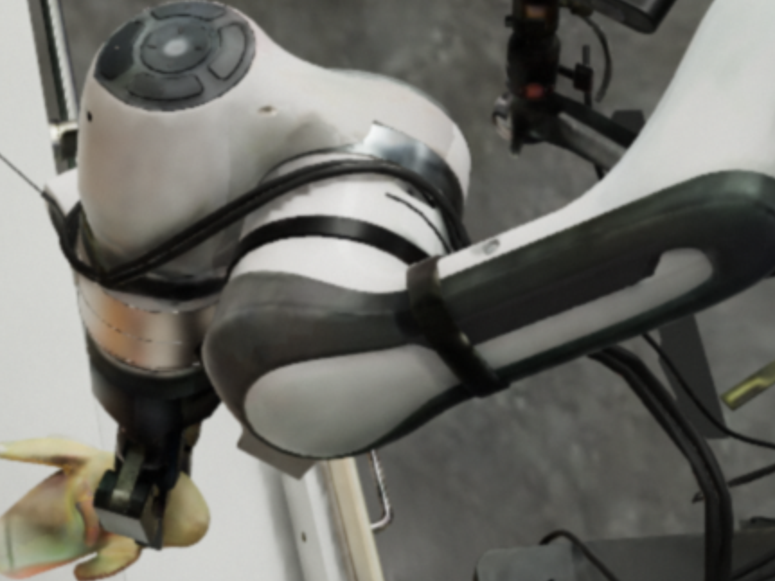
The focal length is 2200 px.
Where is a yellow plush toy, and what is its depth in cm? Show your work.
Position in the image: (65, 518)
Edges: (66, 564), (72, 437)
Span in pixels = sqrt((72 - 66)^2 + (564 - 437)^2) = 127 px
Physical span ≈ 7.4 cm
Depth = focal length * physical span / span in pixels = 2200 * 7.4 / 127 = 128.2 cm
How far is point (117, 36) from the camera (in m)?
0.971
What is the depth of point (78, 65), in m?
2.847
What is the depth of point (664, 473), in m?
2.495
